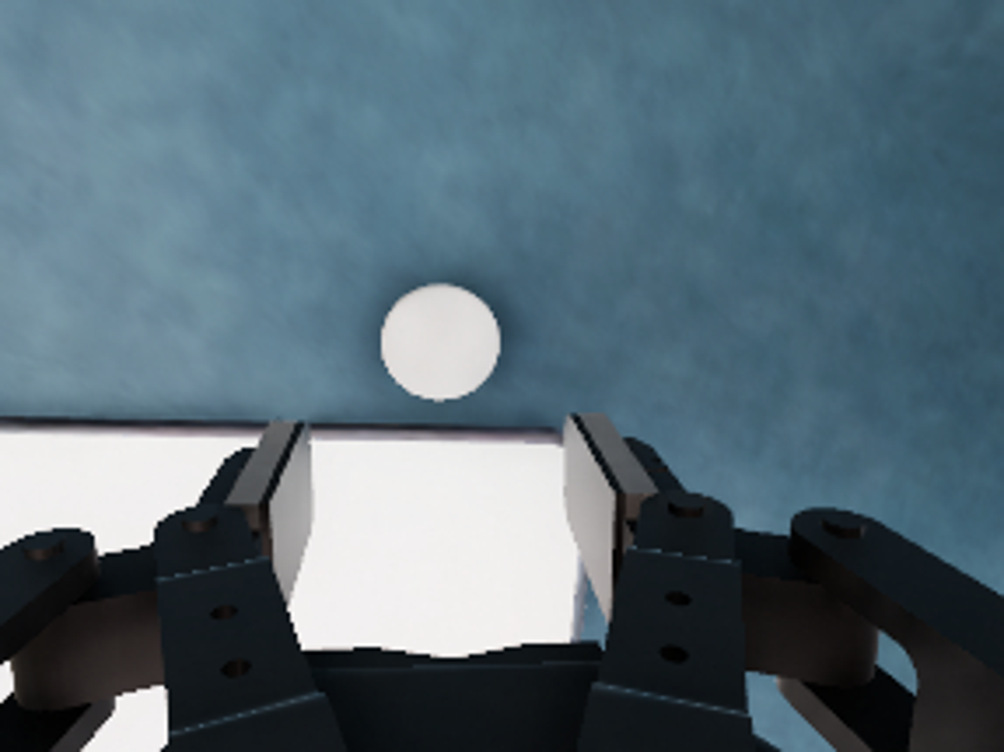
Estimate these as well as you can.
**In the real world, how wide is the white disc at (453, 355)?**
2.9 cm wide.

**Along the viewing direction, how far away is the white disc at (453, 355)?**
19.3 cm or so.

